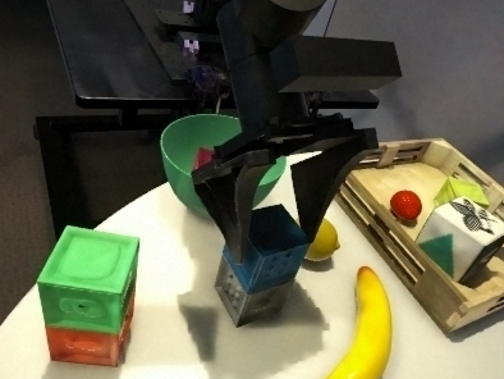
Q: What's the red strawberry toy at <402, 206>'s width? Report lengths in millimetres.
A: 46
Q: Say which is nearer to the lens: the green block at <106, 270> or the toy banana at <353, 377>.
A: green block
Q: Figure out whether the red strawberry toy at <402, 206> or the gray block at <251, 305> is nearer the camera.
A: gray block
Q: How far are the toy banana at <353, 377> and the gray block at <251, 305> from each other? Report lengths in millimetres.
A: 112
